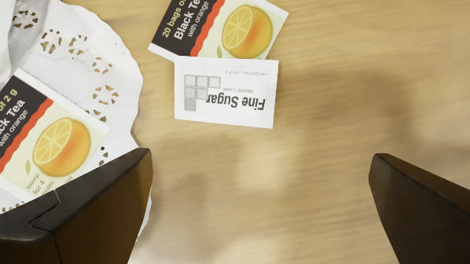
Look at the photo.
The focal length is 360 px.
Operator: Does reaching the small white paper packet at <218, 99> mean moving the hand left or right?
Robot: left
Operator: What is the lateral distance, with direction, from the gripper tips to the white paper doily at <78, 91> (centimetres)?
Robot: 10cm to the left
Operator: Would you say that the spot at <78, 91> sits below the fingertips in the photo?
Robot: no
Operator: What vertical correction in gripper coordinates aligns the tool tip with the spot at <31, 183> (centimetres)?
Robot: 4cm down
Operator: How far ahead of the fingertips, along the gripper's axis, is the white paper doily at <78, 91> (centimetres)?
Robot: 9cm
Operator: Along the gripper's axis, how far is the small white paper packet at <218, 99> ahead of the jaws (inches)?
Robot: 3in
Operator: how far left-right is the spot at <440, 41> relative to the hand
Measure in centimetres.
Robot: 11cm to the right
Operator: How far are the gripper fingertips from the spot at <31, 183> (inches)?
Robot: 5in
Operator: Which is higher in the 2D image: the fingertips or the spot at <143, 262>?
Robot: the fingertips
